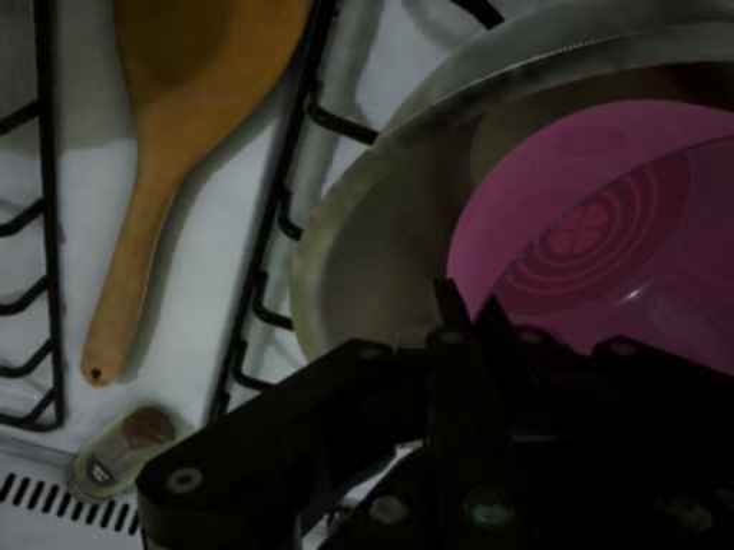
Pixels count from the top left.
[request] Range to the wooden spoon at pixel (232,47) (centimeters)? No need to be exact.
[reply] Maybe 22 centimeters.
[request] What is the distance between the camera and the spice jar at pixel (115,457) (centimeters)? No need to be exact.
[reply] 37 centimeters or so.
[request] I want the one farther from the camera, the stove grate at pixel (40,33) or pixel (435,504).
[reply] Looks like the stove grate at pixel (40,33).
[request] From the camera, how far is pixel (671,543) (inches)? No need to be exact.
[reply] Roughly 3 inches.
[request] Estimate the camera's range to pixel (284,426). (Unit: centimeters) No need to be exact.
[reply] Estimated at 10 centimeters.
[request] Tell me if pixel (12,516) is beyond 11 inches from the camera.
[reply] yes
